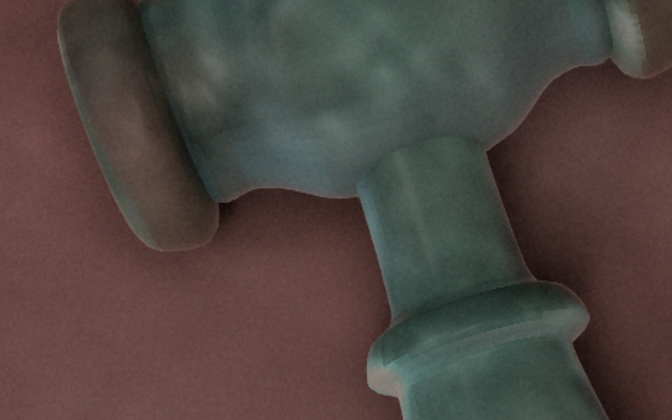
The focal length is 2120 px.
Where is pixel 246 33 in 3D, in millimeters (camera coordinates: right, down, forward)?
(-10, -20, 236)

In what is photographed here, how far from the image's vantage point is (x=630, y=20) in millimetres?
237

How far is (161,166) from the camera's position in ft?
0.776

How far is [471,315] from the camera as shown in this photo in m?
0.227

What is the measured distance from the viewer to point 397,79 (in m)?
0.233

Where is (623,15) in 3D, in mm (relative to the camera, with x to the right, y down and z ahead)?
(32, -22, 237)

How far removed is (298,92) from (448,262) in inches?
0.98

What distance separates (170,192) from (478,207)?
0.113 feet

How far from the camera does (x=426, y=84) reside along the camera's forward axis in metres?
0.234

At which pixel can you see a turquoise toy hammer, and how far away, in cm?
(363,30), 23.2 cm

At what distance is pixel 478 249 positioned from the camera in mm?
235

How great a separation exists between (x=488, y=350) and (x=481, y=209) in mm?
17

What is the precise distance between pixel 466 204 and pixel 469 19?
21 mm

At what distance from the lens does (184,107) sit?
23.9 cm

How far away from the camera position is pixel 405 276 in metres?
0.237
